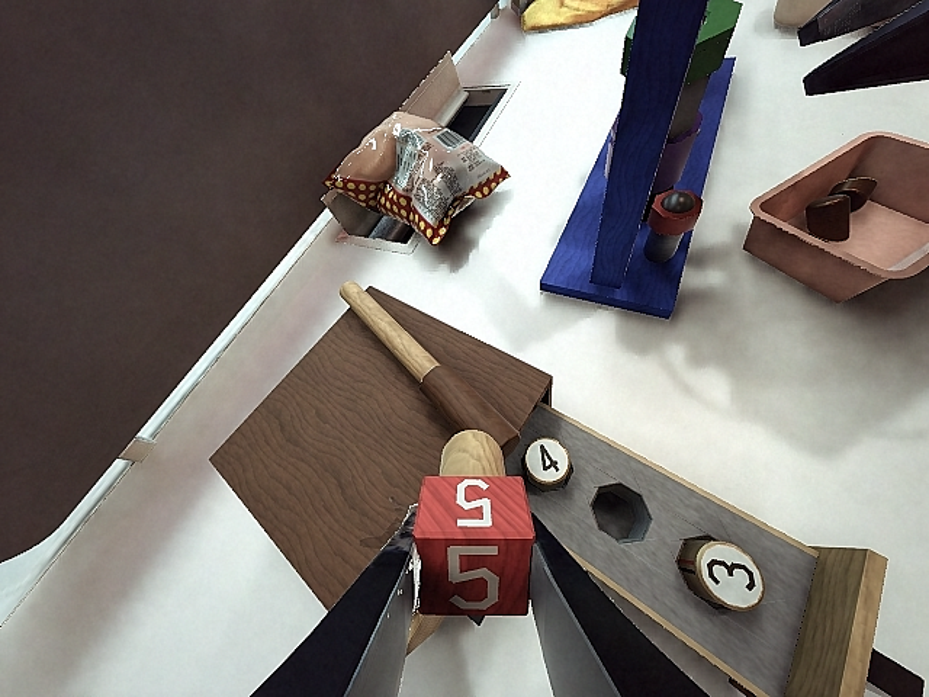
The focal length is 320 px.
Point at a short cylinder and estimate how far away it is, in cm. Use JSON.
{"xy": [733, 568], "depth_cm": 14.0}
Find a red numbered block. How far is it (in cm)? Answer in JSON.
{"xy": [468, 546], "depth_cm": 7.9}
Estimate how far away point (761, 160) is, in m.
0.34
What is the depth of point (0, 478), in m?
0.24
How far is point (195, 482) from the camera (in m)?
0.29
